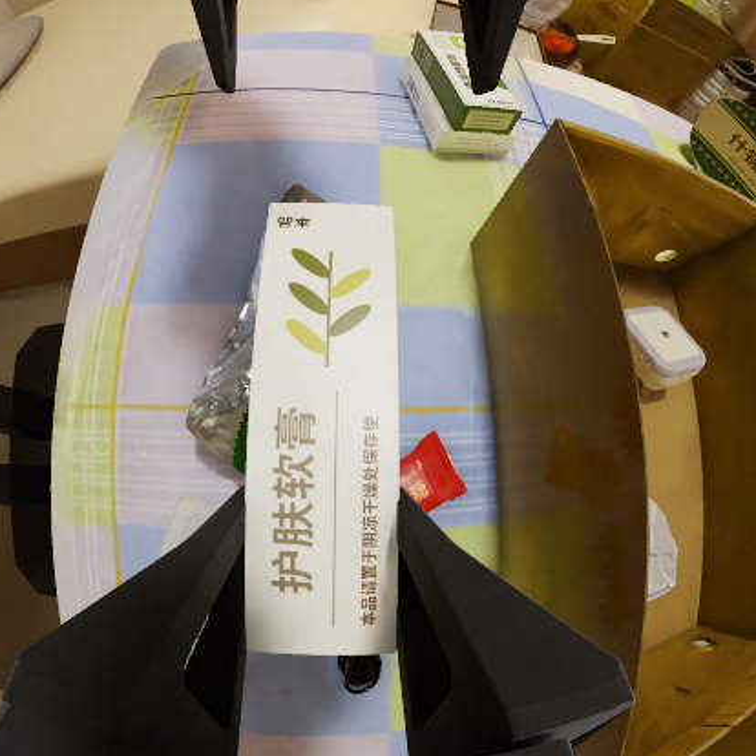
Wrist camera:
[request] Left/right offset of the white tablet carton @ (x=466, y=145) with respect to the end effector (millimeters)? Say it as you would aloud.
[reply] One hundred thirteen millimetres right
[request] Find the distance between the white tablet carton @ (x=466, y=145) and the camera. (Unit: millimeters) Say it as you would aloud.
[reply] Two hundred seventy-nine millimetres
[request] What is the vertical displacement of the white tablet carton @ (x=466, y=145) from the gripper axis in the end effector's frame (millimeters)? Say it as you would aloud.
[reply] One hundred seventeen millimetres up
